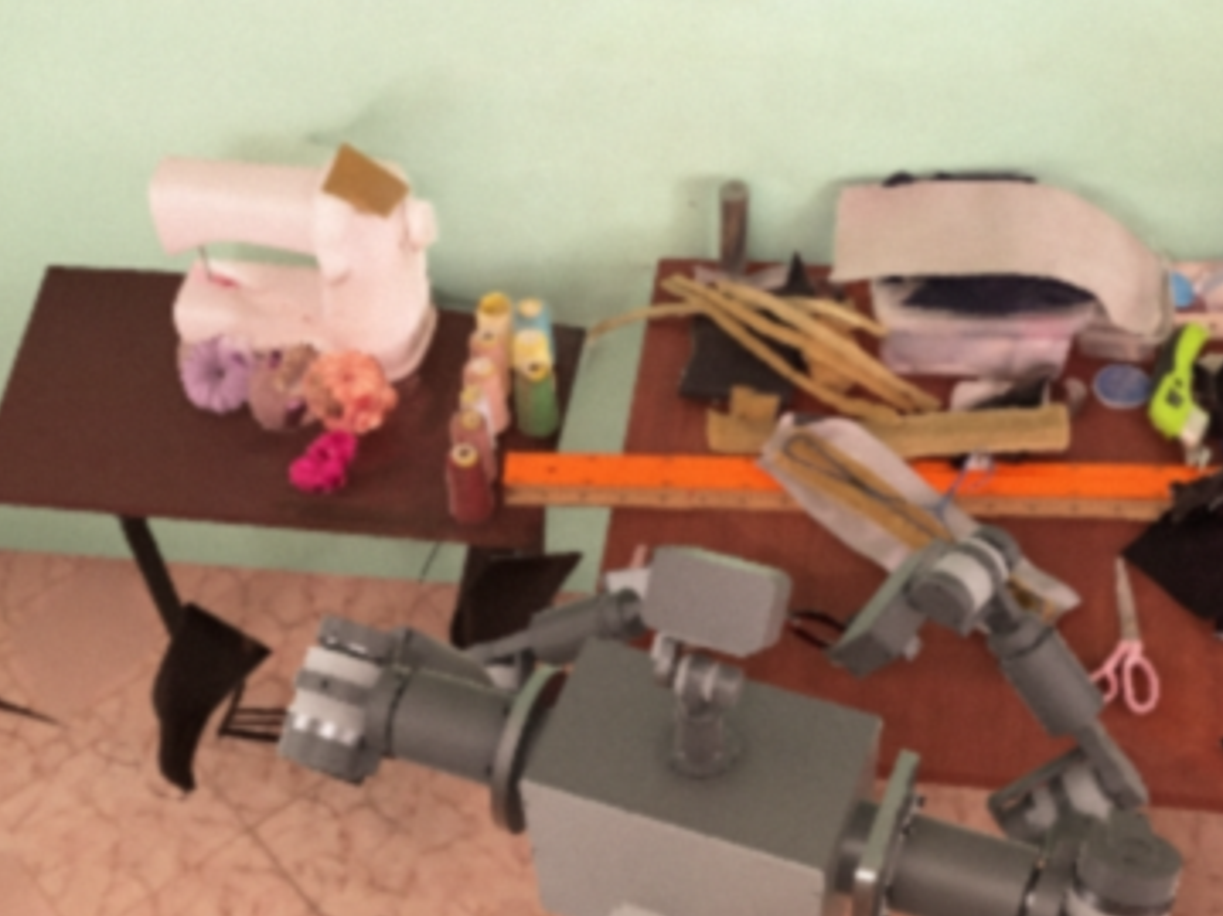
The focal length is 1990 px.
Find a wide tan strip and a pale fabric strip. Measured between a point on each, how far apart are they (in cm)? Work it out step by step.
Wide tan strip: at (914, 434), depth ≈ 249.4 cm
Pale fabric strip: at (955, 209), depth ≈ 254.2 cm
Offset in the image plane ≈ 30.0 cm
Depth offset = 254.2 − 249.4 = 4.8 cm
Total distance = √(offset in the image plane² + depth offset²) = √(30.0² + 4.8²) = 30.4 cm
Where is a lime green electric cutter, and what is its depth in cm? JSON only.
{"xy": [1170, 417], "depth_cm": 247.3}
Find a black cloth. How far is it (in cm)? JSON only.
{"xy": [730, 369], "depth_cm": 258.8}
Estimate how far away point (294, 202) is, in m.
2.582
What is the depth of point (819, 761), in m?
1.775
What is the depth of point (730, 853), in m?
1.745
